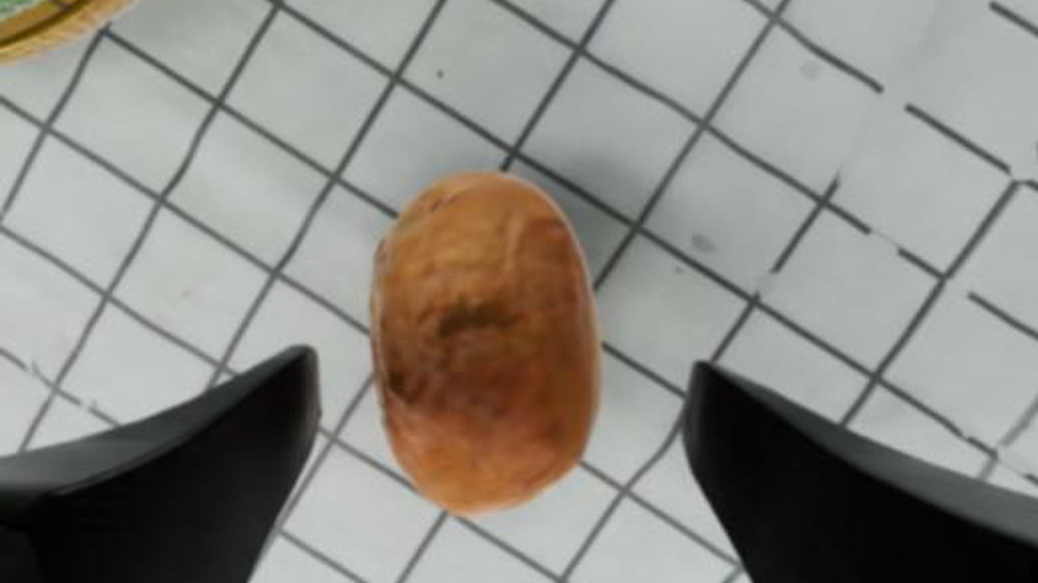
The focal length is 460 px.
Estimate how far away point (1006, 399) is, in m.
0.150
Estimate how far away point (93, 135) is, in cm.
15.9
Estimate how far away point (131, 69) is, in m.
0.156
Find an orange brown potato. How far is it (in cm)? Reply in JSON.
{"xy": [469, 256], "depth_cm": 9.3}
